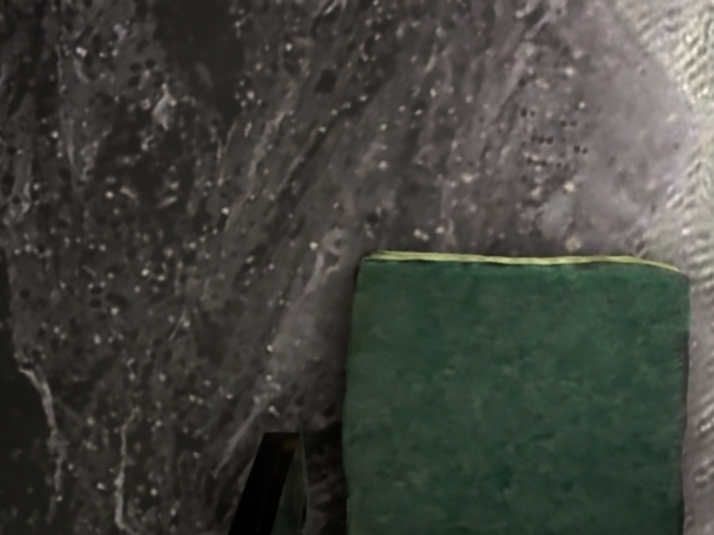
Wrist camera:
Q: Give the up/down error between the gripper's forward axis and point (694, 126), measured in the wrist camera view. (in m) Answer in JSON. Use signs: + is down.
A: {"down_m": -0.058}
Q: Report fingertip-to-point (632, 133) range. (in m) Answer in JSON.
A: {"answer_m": 0.073}
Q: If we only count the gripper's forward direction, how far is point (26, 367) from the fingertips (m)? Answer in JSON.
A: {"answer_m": 0.017}
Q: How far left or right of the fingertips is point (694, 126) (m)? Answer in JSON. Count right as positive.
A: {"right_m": 0.040}
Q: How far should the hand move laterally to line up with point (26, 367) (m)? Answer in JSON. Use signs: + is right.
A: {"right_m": -0.110}
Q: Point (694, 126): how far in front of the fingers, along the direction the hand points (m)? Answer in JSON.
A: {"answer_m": 0.038}
